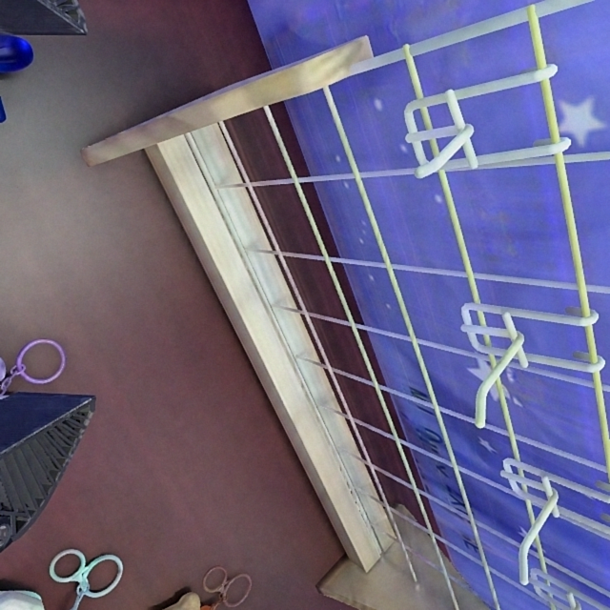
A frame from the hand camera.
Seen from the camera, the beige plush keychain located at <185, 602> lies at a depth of forty-two centimetres.
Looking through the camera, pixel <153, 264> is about thirty-eight centimetres away.
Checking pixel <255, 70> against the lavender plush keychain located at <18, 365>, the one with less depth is the lavender plush keychain located at <18, 365>.
